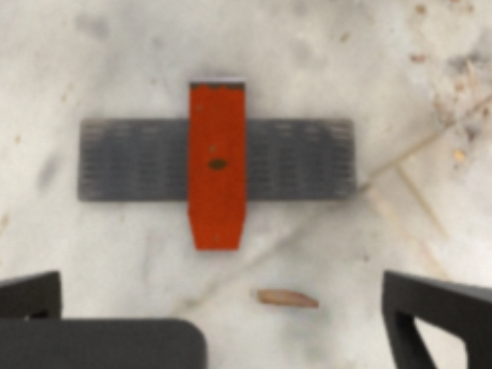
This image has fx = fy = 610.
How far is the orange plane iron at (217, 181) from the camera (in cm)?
36.3
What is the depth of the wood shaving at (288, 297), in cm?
35.0
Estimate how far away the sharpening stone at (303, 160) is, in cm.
36.6
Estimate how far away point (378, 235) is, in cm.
36.3
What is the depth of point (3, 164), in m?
0.370
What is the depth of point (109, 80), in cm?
38.1
